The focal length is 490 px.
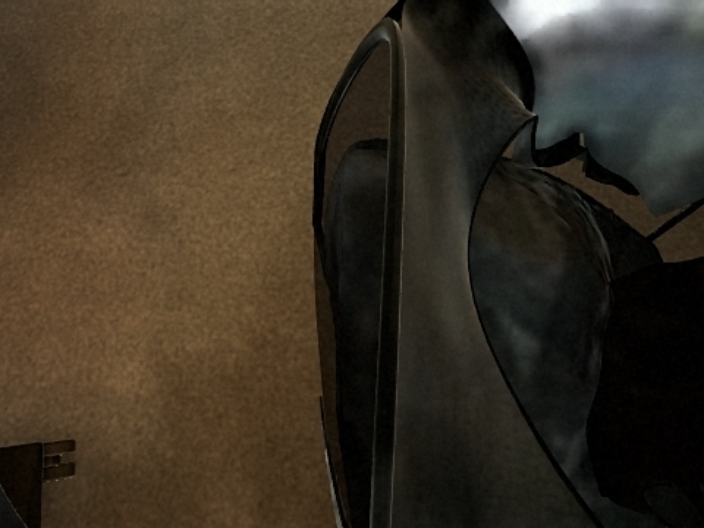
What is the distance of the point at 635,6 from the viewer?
0.695 feet

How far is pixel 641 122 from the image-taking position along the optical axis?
0.273 metres

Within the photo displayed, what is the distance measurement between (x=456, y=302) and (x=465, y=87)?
100 millimetres

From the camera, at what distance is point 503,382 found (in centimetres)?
17.3

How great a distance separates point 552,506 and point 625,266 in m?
0.379

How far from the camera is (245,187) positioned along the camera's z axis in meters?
0.777

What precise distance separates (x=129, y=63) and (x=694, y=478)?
937mm

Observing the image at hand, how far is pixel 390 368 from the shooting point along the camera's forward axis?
0.115 metres

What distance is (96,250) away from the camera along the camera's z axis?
753mm

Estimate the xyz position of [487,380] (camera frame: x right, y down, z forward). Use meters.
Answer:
(0.045, 0.039, 0.167)

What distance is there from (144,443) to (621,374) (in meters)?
0.605

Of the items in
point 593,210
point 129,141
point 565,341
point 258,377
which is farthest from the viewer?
point 129,141

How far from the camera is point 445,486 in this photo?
0.446 ft

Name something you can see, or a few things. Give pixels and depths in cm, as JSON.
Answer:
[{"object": "black cloth", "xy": [682, 399], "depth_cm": 31.8}]

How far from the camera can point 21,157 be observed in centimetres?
80.2

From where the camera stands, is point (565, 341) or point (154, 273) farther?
point (154, 273)

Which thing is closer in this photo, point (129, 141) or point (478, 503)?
point (478, 503)

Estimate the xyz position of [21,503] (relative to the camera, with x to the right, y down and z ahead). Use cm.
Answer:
(-39.4, 28.5, 56.6)
